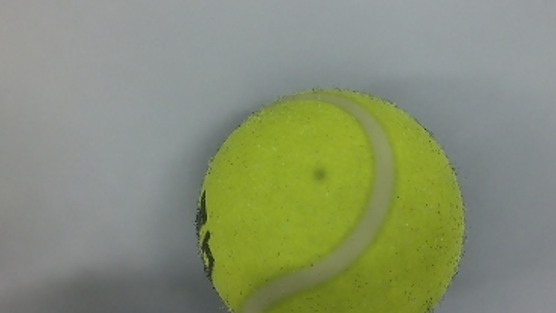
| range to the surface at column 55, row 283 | 22 centimeters |
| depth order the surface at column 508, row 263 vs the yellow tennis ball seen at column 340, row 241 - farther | the surface at column 508, row 263 |
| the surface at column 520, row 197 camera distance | 22 centimeters |
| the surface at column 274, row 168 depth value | 16 centimeters |
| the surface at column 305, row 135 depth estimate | 16 centimeters |
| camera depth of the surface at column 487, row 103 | 21 centimeters |
